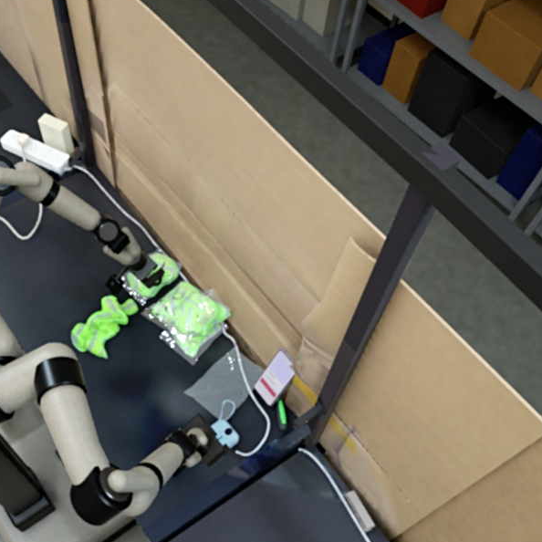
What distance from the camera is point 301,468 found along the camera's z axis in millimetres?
1467

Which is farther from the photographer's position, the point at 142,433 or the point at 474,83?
the point at 474,83

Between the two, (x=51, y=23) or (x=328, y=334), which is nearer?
(x=328, y=334)

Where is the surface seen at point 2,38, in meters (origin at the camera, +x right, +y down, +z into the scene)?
(-0.952, -0.812, 2.174)

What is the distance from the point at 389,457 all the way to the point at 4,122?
1668mm

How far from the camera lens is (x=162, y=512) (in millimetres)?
1366

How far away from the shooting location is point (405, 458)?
121.4cm

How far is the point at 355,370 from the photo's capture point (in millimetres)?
1217

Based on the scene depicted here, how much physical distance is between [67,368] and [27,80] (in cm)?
150.5

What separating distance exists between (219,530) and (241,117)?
0.92m

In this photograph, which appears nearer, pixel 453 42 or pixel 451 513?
pixel 451 513

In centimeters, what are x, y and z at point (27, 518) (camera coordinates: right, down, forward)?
(-75.5, 76.8, 174.4)

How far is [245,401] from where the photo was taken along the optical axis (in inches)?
61.31

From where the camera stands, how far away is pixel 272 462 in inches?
57.88

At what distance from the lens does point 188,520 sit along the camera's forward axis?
136.3cm

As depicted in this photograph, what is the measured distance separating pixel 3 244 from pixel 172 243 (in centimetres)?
50.9

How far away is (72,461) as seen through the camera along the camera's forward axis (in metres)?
0.94
